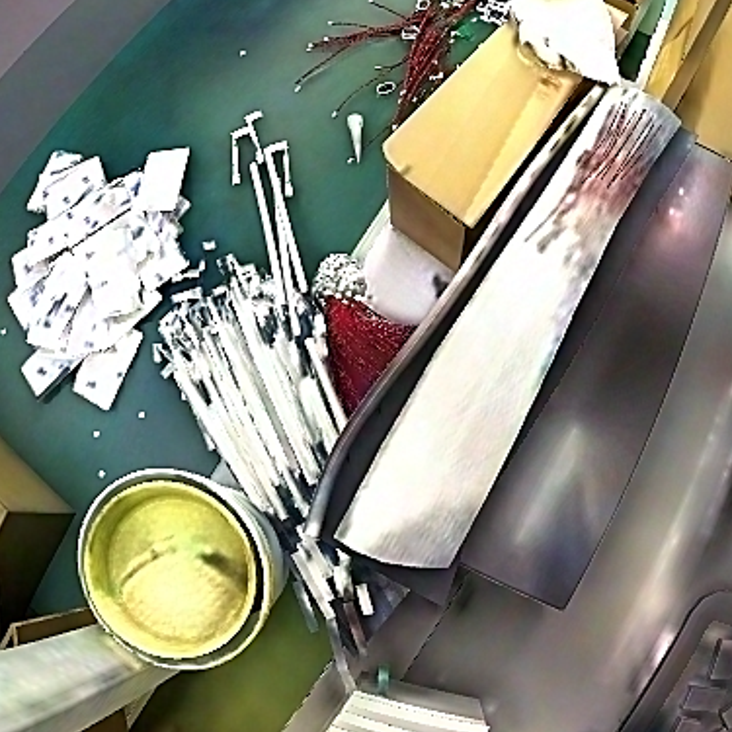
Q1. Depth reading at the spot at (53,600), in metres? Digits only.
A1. 0.424

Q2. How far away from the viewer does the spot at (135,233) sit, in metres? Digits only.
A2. 0.462

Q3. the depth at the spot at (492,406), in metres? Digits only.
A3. 0.324

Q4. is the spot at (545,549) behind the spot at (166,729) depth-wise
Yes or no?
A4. No

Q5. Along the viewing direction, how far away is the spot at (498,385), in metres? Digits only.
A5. 0.326

